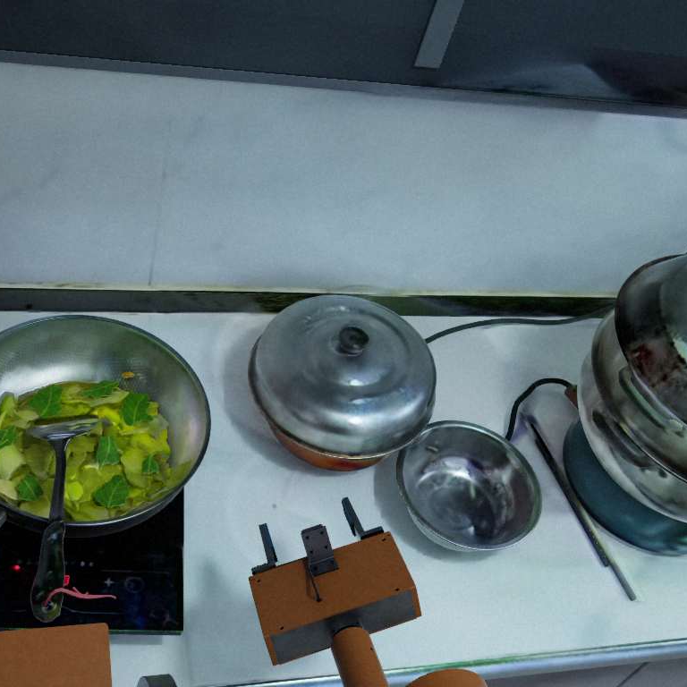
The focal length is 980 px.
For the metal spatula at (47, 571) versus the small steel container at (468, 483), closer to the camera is the metal spatula.
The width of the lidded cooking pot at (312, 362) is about 0.8 feet.
